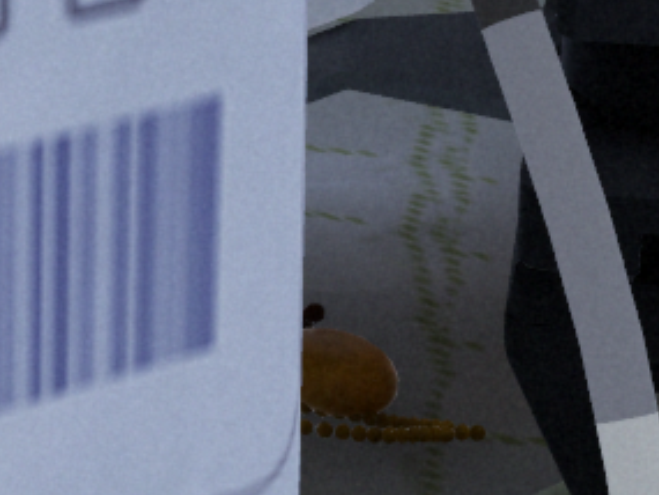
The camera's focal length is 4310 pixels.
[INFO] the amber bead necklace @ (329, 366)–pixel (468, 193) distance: 119 mm
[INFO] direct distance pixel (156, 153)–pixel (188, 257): 11 mm
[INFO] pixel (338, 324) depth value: 876 mm
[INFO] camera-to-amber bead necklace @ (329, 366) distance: 831 mm
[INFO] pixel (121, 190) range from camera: 367 mm
